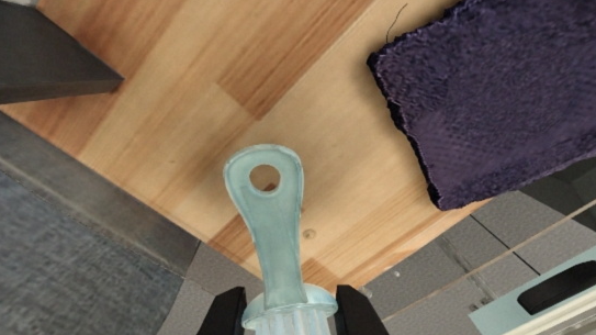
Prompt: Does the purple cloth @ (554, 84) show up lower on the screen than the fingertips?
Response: no

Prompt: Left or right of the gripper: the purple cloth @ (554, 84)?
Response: right

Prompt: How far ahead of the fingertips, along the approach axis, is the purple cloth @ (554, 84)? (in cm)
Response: 3.5 cm

